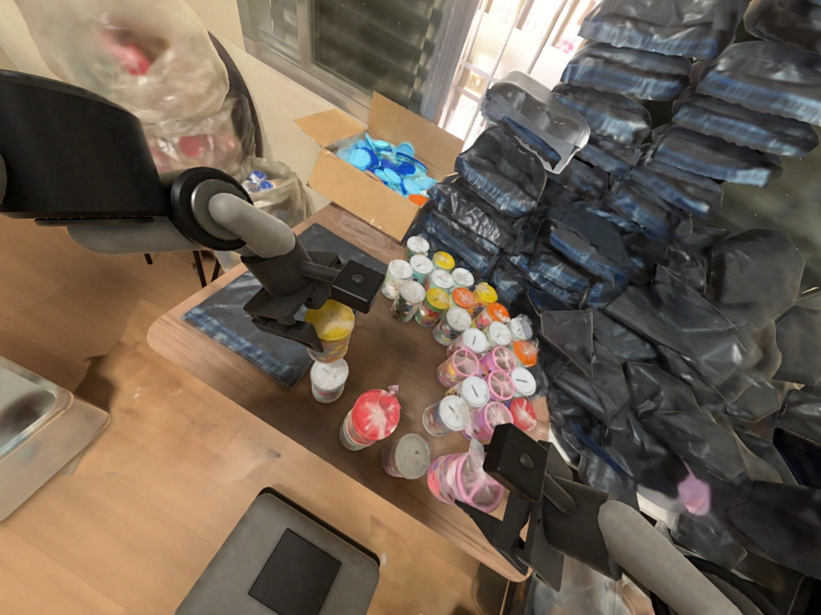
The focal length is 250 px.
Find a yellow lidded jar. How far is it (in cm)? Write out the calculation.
Pixel: (331, 354)
Edges: (311, 357), (347, 346)
Span in the image = sqrt((347 - 311)^2 + (357 - 346)^2) = 38 px
Actual span ≈ 5.7 cm
Distance = focal length * actual span / span in the image = 250 * 5.7 / 38 = 37.5 cm
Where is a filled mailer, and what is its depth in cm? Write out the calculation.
Pixel: (519, 172)
Edges: (472, 144), (538, 199)
Span in the image = sqrt((538 - 472)^2 + (199 - 144)^2) = 86 px
Actual span ≈ 18.9 cm
Distance = focal length * actual span / span in the image = 250 * 18.9 / 86 = 54.9 cm
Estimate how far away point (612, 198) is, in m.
0.603
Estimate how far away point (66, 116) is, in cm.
11.4
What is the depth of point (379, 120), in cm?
81.9
